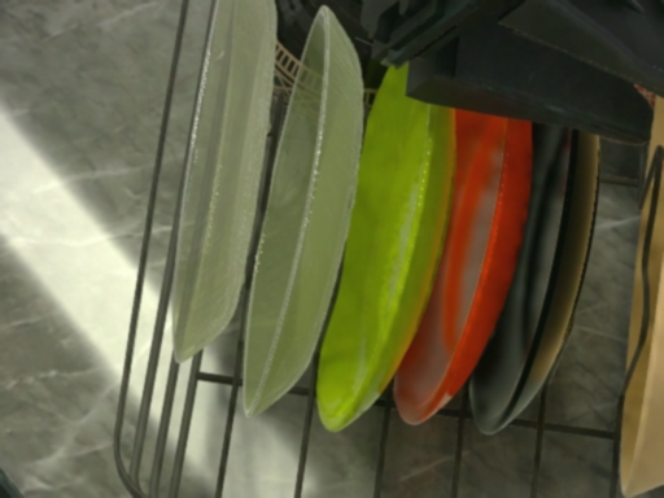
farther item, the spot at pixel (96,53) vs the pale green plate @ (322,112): the spot at pixel (96,53)
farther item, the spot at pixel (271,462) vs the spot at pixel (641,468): the spot at pixel (271,462)
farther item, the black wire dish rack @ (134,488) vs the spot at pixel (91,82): the spot at pixel (91,82)
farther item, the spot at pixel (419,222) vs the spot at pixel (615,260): the spot at pixel (615,260)
